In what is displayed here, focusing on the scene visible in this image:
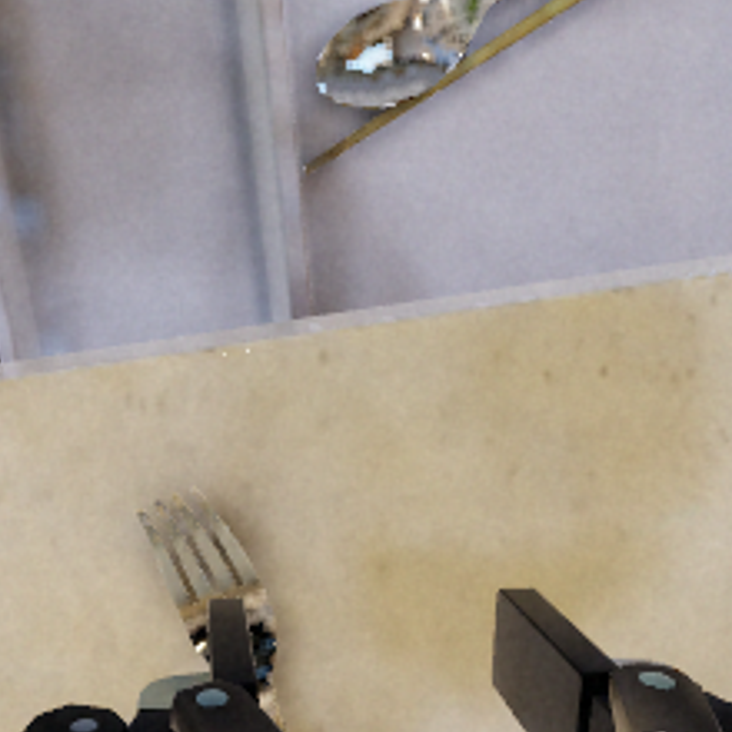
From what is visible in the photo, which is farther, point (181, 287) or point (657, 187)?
point (657, 187)

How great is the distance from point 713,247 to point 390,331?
0.807ft

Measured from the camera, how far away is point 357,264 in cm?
39.0

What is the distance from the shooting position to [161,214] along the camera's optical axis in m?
0.366

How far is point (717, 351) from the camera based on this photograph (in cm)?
25.3

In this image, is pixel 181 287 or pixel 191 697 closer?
pixel 191 697

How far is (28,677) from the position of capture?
22.1cm

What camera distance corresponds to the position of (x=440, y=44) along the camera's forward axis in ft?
1.244

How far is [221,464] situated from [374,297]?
182mm

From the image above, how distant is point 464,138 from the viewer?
392 millimetres

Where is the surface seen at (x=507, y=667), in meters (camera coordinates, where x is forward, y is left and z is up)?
(0.161, -0.026, -0.058)

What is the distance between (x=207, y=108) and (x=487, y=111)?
119 mm

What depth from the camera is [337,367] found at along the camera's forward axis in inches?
9.01

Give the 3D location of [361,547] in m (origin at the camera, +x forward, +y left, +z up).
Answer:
(0.238, 0.002, -0.053)

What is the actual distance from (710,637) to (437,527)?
0.093 metres

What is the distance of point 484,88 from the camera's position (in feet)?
1.281

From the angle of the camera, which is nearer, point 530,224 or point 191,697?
point 191,697
